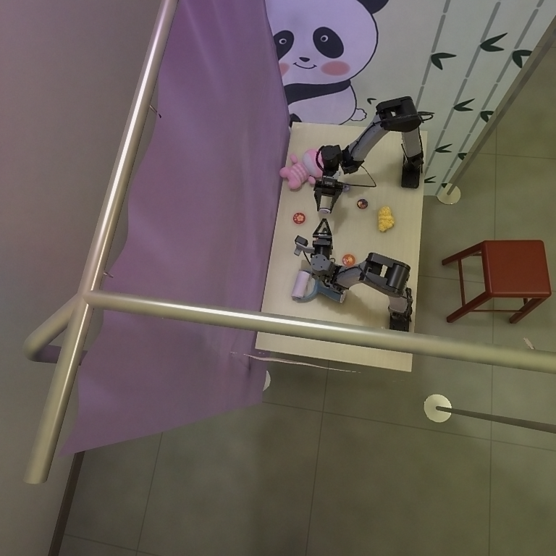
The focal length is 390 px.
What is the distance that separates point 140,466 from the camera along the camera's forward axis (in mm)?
2138

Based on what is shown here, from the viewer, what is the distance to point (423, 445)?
6.651ft

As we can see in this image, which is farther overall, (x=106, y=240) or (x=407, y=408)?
(x=407, y=408)

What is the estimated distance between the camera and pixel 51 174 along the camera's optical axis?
1700 mm

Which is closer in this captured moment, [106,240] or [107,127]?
[106,240]

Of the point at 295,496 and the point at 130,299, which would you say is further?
the point at 295,496

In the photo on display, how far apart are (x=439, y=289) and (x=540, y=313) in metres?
0.537

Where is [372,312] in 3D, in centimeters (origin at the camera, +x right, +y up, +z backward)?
(35.8, -13.0, -149.7)

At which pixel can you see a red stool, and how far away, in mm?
[517, 280], 1749 mm

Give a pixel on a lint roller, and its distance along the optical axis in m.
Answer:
(301, 282), 1.510 m

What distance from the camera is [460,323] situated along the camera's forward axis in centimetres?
217.0

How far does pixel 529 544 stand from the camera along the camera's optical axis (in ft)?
6.137

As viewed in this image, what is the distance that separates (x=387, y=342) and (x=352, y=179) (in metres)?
1.348

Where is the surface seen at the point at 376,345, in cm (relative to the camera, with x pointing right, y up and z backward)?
(10.3, -7.1, -41.3)

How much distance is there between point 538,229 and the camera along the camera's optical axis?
2264 millimetres

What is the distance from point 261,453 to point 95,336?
110.4cm

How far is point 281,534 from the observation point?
1985mm

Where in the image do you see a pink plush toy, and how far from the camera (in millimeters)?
[302,174], 1625 millimeters

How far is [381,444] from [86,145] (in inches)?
82.79

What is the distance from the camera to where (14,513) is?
172.9 centimetres
